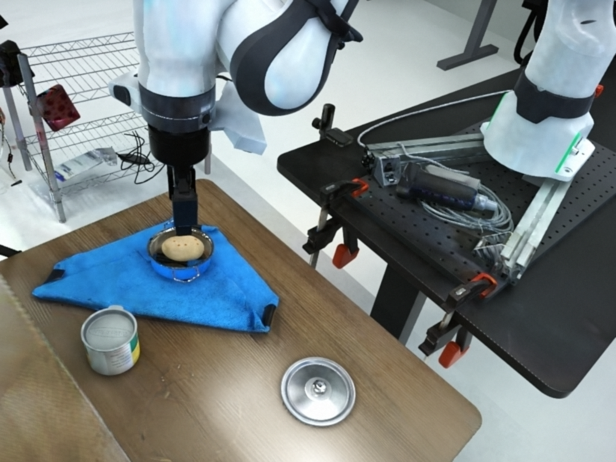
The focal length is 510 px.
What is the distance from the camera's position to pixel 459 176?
33.57 inches

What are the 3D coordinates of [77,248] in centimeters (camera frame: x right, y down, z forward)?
(-35.7, 2.7, 79.7)

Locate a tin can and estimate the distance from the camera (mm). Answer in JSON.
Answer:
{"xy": [117, 366], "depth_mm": 642}

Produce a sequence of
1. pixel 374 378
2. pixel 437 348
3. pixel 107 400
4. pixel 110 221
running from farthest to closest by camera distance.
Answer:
1. pixel 110 221
2. pixel 437 348
3. pixel 374 378
4. pixel 107 400

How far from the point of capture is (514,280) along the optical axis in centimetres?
75.3

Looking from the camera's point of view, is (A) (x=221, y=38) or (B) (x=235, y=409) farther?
(B) (x=235, y=409)

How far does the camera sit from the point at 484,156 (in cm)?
98.6

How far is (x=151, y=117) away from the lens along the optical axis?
0.59m

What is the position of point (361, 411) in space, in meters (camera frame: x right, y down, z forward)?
(0.069, 0.233, 0.665)

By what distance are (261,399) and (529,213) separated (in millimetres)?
508

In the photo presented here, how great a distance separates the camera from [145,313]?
716mm

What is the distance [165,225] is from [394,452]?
1.630 feet

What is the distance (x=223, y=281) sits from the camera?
775mm

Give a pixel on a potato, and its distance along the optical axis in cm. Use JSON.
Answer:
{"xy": [177, 252], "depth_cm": 77.7}

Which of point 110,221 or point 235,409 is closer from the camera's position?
point 235,409

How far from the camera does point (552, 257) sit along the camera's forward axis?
32.93 inches

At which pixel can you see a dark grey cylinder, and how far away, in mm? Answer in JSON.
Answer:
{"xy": [429, 188], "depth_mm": 841}

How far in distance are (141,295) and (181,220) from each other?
0.486 ft

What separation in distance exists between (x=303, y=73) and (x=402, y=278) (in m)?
0.48

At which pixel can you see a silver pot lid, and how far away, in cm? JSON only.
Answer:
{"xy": [304, 396], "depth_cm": 66.5}

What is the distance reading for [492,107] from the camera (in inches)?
47.20
